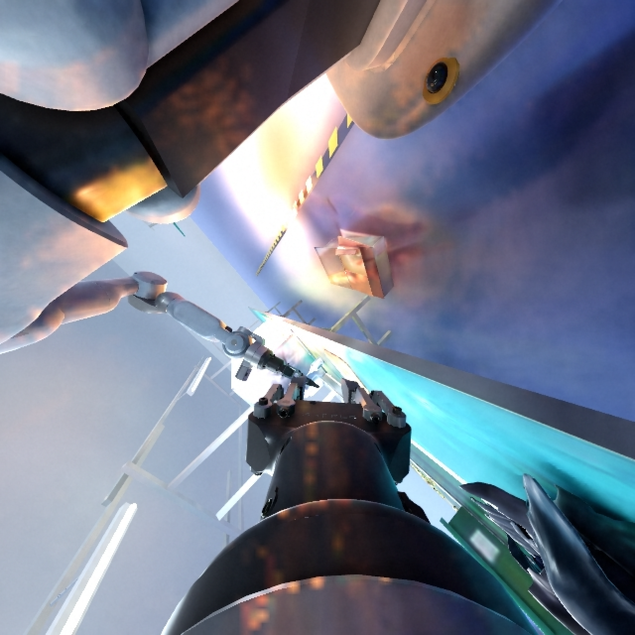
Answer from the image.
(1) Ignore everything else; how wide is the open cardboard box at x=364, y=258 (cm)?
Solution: 39.3 cm
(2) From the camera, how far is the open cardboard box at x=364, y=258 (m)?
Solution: 1.194 m
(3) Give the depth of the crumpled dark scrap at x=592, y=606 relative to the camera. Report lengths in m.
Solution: 0.140 m
